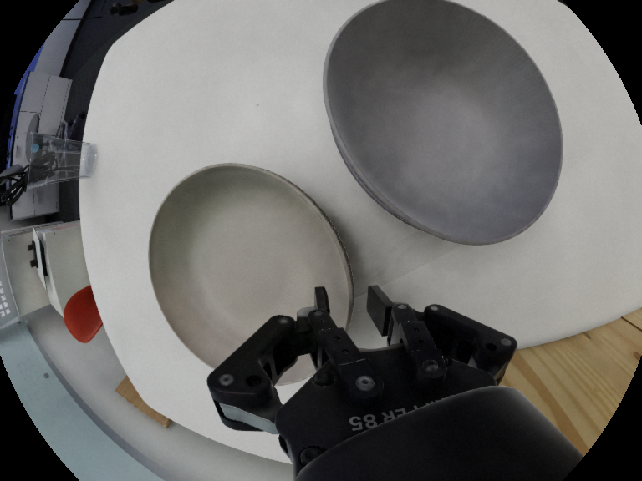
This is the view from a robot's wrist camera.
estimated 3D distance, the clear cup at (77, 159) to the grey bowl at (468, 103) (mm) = 553
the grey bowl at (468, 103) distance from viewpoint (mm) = 153
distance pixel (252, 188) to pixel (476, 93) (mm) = 225
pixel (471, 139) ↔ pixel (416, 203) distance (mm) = 84
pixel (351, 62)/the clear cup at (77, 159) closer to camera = pixel (351, 62)
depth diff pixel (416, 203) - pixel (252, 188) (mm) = -46
